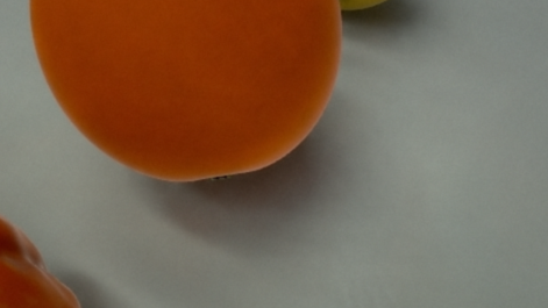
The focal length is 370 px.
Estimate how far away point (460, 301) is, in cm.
10.0
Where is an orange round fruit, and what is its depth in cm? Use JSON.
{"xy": [178, 40], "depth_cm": 6.4}
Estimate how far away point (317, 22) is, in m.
0.08
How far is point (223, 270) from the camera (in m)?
0.11
